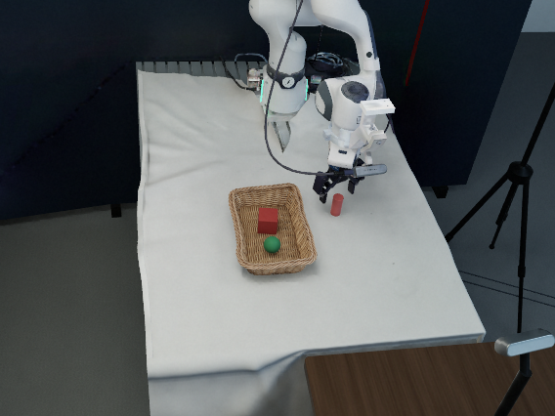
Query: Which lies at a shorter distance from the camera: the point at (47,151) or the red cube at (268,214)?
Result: the red cube at (268,214)
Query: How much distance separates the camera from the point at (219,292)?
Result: 1.70 meters
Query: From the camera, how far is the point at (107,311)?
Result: 2.55 meters
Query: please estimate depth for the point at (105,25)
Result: 2.31 meters
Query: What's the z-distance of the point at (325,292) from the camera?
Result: 1.73 meters
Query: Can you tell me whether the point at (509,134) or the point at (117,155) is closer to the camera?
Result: the point at (117,155)
